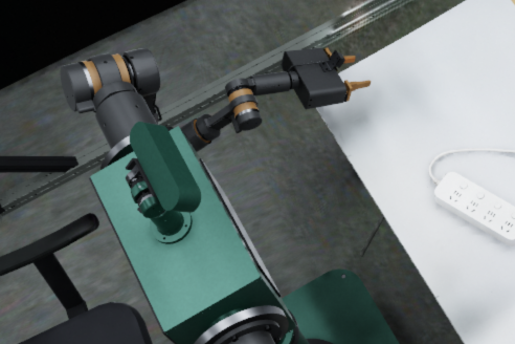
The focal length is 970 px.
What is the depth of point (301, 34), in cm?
314.5
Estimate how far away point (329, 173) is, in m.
2.932
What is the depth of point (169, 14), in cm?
328.2
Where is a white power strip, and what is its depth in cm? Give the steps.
Location: (473, 211)
Edges: (472, 224), (490, 193)
Size in the image = sqrt((490 - 472)^2 + (224 - 193)^2) = 36 px
True size: about 7.3 cm
Depth = focal length * true size / size in the image = 970 * 7.3 / 36 = 196.7 cm
